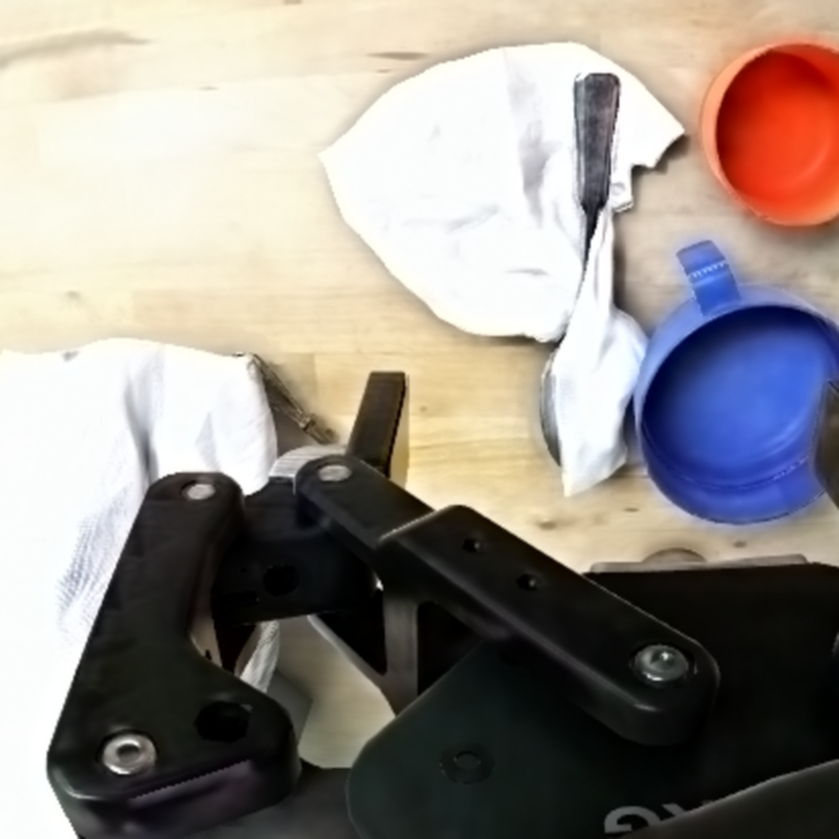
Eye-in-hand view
Input: To get the tool pointing straight at the orange bowl at (799, 159), which way do I go and by how much (metres)? No need to be exact. Answer in a sentence.
Output: The move is 0.12 meters right and 0.03 meters up.
Input: distance from camera to the metal spoon at (595, 184) (metres)? No need to be exact. Tell me briefly.
Output: 0.34 meters.
Input: How far must the fingertips go to be at the white napkin at (495, 141) (metres)? No need to be exact. Tell me briefly.
Output: Something like 0.19 meters.
Input: if the hand moves 0.08 meters straight ahead, does it still fall short of the orange bowl at (799, 159)
Output: yes
Input: Before grasping, in my camera's picture, do I need to go up or down to point straight at the metal spoon at (595, 184)? Tell me briefly.
Output: Up from the camera's view.
Input: Please say if point (330, 404) is on the left or right of the tool. Answer in a sentence.
Output: The answer is left.
Input: How far in the gripper's pointing direction does the blue bowl at (760, 418) lie beyond the fingertips (metres)? No need to be exact. Tell me briefly.
Output: 0.18 meters in the pointing direction.
Input: What's the image-vertical offset of the blue bowl at (760, 418) from the gripper's line in the wrist camera (metres)? No need to be exact. Tell me briefly.
Output: Should be 0.10 meters down.
